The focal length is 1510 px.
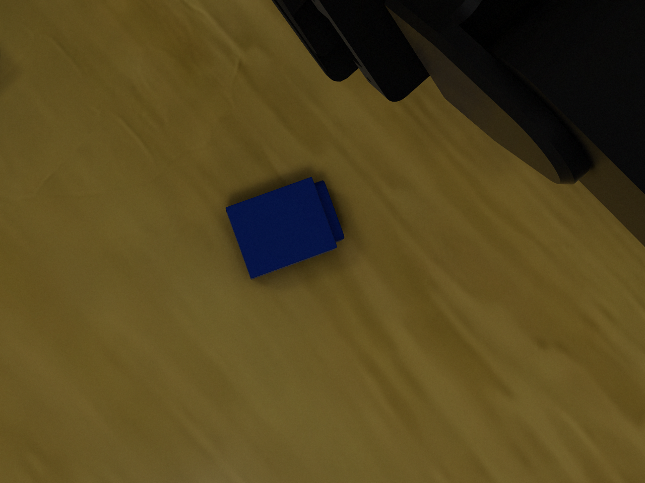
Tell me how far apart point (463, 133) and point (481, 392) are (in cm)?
11.5

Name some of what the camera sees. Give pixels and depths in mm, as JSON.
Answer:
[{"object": "blue brick", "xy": [270, 221], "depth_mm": 632}]

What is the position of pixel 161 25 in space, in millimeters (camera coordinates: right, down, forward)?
(-71, -95, 665)

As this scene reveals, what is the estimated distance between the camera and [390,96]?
533 millimetres

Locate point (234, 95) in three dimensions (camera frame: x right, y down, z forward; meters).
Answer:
(-0.039, -0.065, 0.665)

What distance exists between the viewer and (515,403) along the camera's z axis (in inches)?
26.22

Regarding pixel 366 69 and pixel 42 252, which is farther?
pixel 42 252

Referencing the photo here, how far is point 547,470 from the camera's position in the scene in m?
0.665

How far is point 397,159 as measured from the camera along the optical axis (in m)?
0.668

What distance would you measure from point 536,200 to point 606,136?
0.246m

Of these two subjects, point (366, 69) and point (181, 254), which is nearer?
point (366, 69)

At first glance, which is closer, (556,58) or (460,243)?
(556,58)

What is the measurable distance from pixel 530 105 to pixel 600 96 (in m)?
0.022

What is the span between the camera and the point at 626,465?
66.7 centimetres

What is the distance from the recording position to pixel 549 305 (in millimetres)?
669

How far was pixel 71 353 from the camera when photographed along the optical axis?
65.7 cm

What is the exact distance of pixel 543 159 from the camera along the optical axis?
0.451 meters

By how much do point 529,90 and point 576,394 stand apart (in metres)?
0.255
